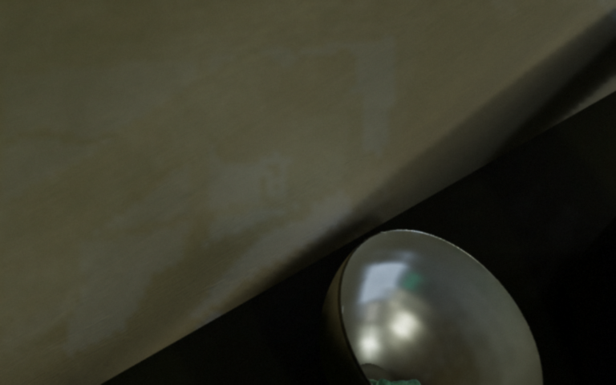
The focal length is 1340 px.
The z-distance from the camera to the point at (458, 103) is 0.58 meters.
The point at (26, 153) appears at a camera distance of 0.28 meters.
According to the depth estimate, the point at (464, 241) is 0.80 meters from the camera.
